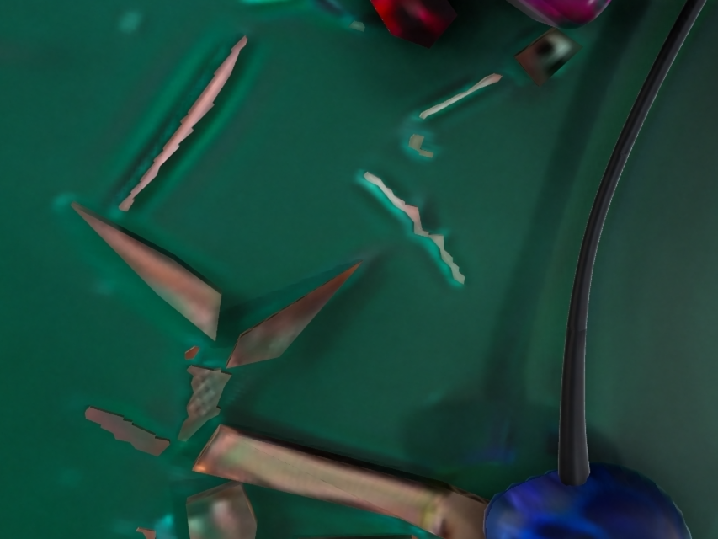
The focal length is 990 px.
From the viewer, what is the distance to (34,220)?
0.649 ft

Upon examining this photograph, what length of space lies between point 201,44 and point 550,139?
71mm

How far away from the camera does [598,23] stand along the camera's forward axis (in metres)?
0.191

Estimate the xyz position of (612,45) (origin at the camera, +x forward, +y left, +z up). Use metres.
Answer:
(0.192, -0.049, 0.044)

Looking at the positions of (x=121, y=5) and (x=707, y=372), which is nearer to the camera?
(x=121, y=5)

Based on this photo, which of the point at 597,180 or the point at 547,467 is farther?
the point at 547,467

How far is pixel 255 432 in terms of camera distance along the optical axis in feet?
0.709

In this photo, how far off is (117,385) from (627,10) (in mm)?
128

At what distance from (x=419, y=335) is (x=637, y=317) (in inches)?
1.86

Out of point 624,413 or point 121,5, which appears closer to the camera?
point 121,5

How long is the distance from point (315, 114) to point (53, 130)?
1.98 inches

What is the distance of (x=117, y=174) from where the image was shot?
0.196m

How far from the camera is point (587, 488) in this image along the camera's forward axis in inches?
8.01

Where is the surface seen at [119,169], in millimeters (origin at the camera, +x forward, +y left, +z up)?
(195, 47, 19)

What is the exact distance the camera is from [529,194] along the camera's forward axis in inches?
7.94

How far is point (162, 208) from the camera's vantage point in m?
0.198

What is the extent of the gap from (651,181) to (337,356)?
0.245ft

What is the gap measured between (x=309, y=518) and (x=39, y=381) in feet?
0.217

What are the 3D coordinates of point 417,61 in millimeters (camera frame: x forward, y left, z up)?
(191, -11, 40)

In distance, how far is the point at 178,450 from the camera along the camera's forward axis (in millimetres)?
217

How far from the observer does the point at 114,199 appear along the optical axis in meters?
0.197
